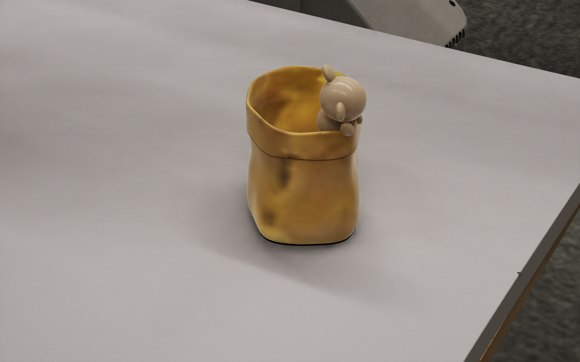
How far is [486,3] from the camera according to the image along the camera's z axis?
7.805 feet

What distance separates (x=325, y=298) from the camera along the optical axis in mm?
555

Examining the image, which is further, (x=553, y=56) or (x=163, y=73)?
(x=553, y=56)

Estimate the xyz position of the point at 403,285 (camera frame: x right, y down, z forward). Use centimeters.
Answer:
(6.3, 5.8, 56.5)

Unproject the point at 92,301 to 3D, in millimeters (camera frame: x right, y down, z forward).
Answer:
(-107, 65, 553)

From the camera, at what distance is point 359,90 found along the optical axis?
1.813 ft

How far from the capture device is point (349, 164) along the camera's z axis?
575 mm

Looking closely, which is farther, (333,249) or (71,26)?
(71,26)

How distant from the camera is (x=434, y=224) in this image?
614 mm

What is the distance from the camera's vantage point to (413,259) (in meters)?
0.58

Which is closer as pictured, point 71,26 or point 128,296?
point 128,296

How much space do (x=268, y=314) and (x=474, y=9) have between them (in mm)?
1913

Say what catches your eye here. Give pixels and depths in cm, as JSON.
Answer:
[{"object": "yellow holder", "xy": [299, 199], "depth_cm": 57.6}]

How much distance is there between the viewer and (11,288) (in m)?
0.56

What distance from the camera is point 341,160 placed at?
567 mm

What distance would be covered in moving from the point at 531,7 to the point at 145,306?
6.483 ft

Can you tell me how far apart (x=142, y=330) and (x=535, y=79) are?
0.39m

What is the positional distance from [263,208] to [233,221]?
0.04 metres
